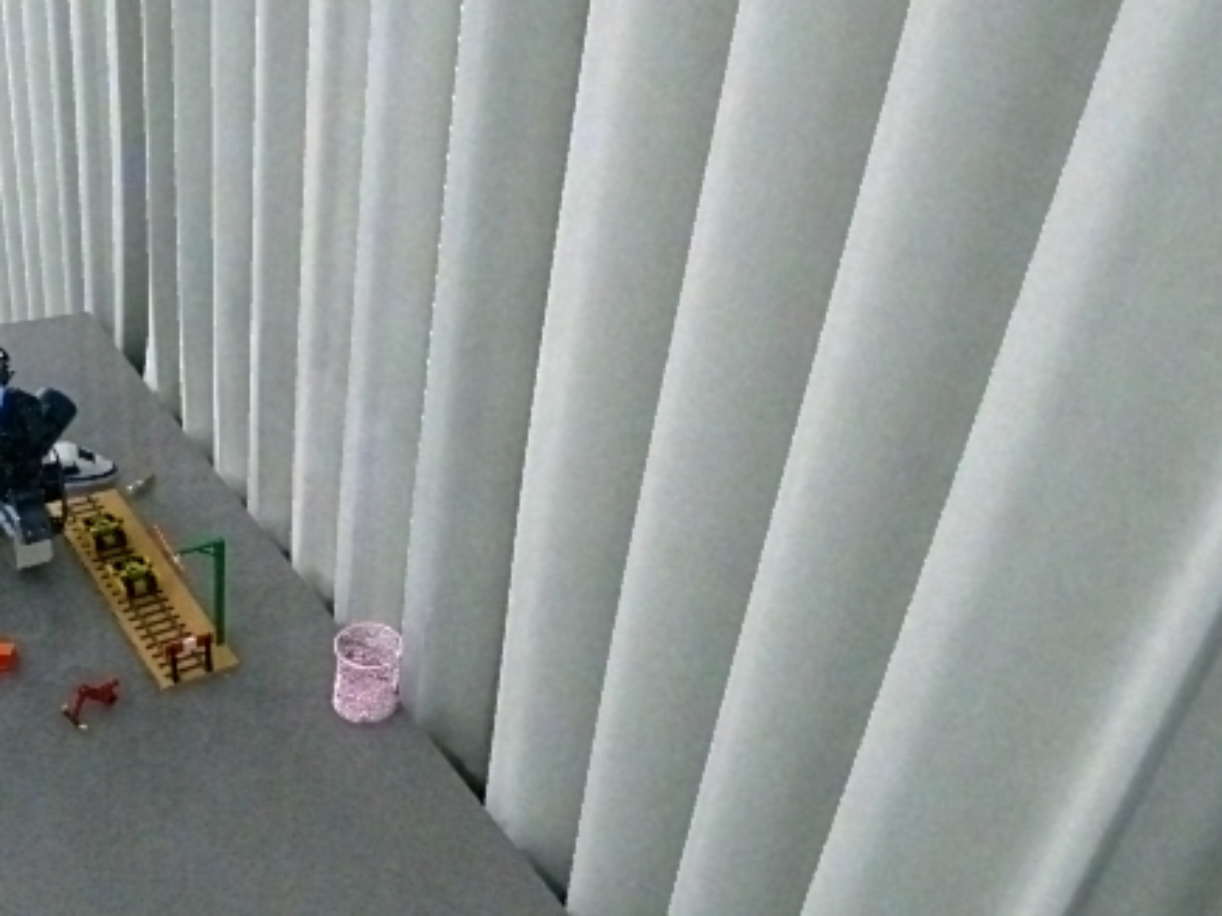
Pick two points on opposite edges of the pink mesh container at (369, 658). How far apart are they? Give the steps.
True span ≈ 13.1 cm
Endpoints: (369, 620), (369, 721)
Apparent span = 721 - 620 = 101 px
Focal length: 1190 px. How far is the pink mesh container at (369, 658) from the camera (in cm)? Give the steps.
Depth = focal length × true span / apparent span = 1190 × 13.1 / 101 = 154.3 cm
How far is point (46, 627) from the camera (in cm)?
164.9
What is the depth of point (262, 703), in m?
1.581
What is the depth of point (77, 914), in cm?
127.2
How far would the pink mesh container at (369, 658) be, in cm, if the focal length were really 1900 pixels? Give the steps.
Depth = focal length × true span / apparent span = 1900 × 13.1 / 101 = 246.4 cm
